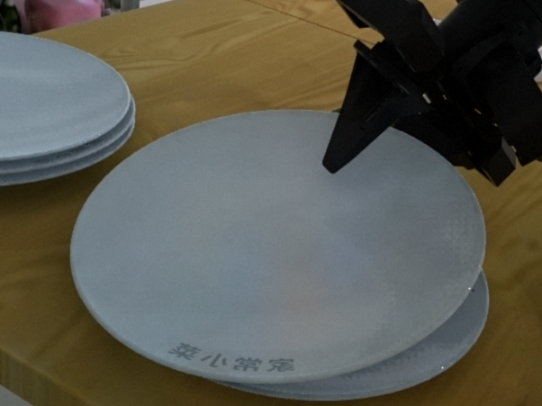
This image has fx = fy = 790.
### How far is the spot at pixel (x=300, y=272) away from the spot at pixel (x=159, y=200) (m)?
0.104

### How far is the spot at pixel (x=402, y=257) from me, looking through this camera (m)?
0.445

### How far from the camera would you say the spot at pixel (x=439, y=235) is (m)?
0.451

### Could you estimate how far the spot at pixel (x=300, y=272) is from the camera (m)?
0.446

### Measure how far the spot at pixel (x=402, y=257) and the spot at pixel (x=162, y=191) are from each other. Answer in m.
0.156

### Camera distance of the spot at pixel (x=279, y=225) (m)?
0.479

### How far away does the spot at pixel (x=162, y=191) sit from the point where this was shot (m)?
0.499

